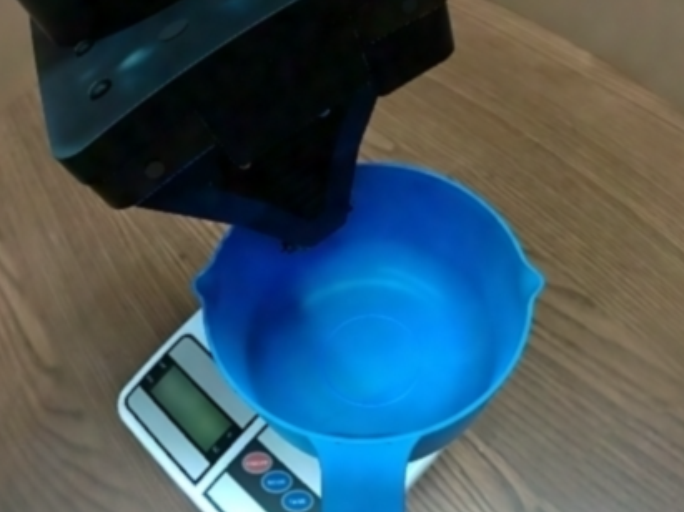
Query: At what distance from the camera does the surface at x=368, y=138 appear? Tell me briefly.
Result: The surface at x=368, y=138 lies at roughly 0.412 meters from the camera.
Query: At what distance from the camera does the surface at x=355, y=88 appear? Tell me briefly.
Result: The surface at x=355, y=88 lies at roughly 0.083 meters from the camera.
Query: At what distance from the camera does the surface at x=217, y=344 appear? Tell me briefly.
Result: The surface at x=217, y=344 lies at roughly 0.135 meters from the camera.
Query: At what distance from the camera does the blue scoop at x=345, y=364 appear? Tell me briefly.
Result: The blue scoop at x=345, y=364 lies at roughly 0.176 meters from the camera.
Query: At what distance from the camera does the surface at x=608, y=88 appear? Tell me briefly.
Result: The surface at x=608, y=88 lies at roughly 0.448 meters from the camera.
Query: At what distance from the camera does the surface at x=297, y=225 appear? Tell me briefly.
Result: The surface at x=297, y=225 lies at roughly 0.158 meters from the camera.
